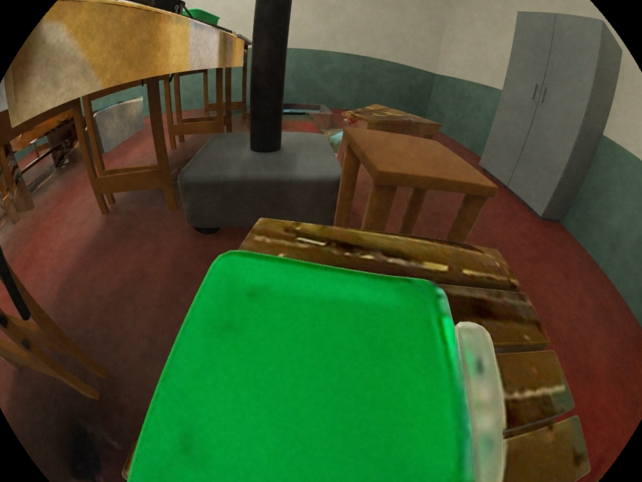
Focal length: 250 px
### How much distance lies between the wooden workbench at (x=142, y=46) and the stool at (x=389, y=152), point to point?
0.506 metres

### If you stretched a string from point (x=514, y=307) straight to point (x=446, y=361), how long would it be?
0.129 metres

### What's the distance to point (x=262, y=278) from the camera position?
0.134 metres

